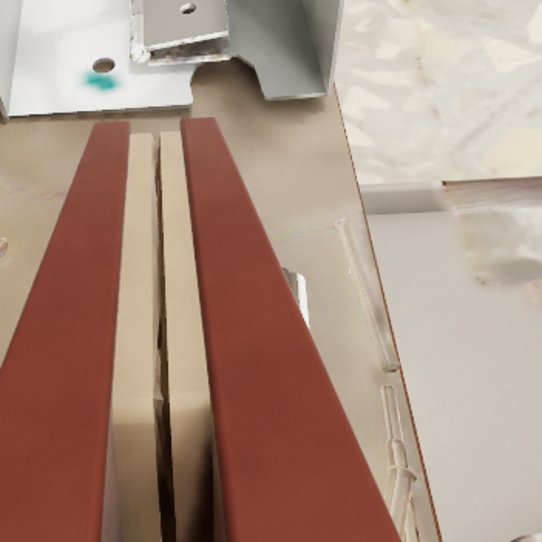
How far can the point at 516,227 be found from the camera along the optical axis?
0.344 metres

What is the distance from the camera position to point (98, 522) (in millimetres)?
27

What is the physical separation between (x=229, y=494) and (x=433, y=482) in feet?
0.852

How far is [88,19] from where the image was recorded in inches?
5.85

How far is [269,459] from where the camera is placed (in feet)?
0.099

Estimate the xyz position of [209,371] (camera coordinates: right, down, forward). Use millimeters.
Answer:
(-3, 5, 35)

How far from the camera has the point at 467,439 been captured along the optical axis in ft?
0.929

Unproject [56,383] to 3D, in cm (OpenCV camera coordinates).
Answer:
(-1.0, 0.5, 3.3)

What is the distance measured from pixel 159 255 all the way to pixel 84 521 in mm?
24

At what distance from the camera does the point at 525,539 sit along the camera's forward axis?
0.200 meters

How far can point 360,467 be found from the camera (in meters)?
0.030

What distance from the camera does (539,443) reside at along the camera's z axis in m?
0.285

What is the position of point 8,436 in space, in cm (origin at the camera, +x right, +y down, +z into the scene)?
(-1.2, 0.7, 3.0)

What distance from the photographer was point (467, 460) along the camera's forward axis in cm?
27.8
